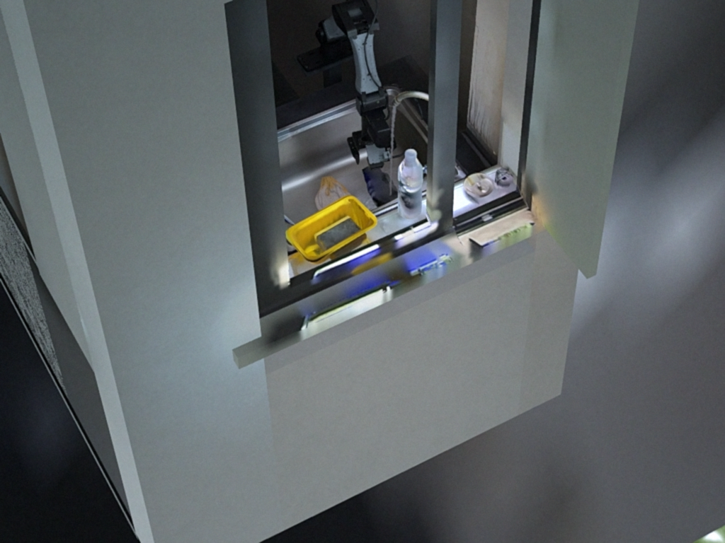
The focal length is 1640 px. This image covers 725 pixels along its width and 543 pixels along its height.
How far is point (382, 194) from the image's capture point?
4700 mm

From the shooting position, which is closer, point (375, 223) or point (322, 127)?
point (375, 223)

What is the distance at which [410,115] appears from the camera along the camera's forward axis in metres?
4.692

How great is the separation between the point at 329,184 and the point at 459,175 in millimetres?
430

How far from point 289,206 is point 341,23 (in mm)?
593

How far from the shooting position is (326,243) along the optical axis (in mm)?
4184

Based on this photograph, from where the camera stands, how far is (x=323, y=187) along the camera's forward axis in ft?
15.594

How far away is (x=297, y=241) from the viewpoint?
164.74 inches

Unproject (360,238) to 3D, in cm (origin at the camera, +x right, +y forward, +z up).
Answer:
(-0.5, 419.4, 8.4)

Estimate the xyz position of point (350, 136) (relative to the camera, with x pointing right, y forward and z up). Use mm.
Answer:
(-36, 4772, 393)

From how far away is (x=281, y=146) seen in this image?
4.658 metres

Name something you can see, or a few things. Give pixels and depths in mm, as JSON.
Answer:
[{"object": "small round dish", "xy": [479, 181], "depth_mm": 4331}, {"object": "yellow plastic basket", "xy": [322, 218], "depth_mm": 4211}, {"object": "clear water bottle", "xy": [411, 199], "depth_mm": 4197}, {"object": "tap spout", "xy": [397, 102], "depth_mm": 4365}]

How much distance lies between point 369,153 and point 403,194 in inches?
18.57

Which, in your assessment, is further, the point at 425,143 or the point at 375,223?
the point at 425,143

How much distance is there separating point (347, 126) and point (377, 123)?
211 mm

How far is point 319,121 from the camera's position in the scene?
468.6cm

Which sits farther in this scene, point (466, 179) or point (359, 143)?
point (359, 143)

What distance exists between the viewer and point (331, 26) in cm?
463.4
